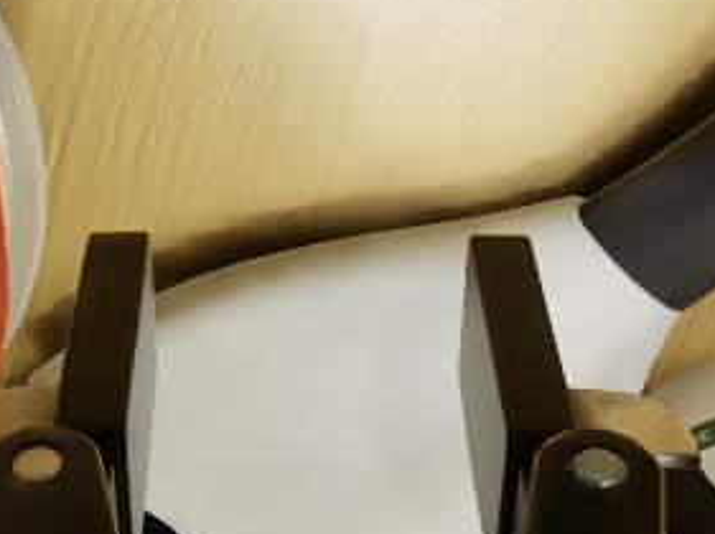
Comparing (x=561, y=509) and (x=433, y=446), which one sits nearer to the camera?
(x=561, y=509)

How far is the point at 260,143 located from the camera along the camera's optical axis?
347 millimetres

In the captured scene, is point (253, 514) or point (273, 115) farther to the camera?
point (253, 514)

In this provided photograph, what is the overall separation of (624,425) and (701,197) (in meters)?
0.177

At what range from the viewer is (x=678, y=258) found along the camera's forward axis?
1.103 ft

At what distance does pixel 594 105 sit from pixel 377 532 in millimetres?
113

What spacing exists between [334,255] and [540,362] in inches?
7.42

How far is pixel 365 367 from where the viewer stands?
1.152 feet

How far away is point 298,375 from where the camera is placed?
35.2 cm

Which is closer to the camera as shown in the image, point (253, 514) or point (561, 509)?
point (561, 509)

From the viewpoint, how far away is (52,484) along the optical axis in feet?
0.456

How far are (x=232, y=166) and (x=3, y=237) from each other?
9.1 centimetres

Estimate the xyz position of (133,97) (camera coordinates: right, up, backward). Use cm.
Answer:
(-4.9, 3.7, -33.9)

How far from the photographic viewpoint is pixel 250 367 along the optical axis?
35.1 centimetres

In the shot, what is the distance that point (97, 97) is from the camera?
13.33 inches

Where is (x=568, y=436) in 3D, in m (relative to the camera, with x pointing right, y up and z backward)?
(0.020, -0.016, -0.147)

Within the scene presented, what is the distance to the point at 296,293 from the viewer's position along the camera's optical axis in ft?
1.135

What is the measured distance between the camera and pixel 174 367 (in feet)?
1.155

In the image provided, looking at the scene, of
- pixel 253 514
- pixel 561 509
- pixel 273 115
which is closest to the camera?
pixel 561 509

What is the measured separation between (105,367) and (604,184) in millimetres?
218

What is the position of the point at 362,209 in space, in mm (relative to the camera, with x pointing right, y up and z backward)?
(1, 13, -359)

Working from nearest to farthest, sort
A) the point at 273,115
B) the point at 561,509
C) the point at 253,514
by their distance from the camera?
the point at 561,509 < the point at 273,115 < the point at 253,514

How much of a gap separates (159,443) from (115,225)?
51 millimetres
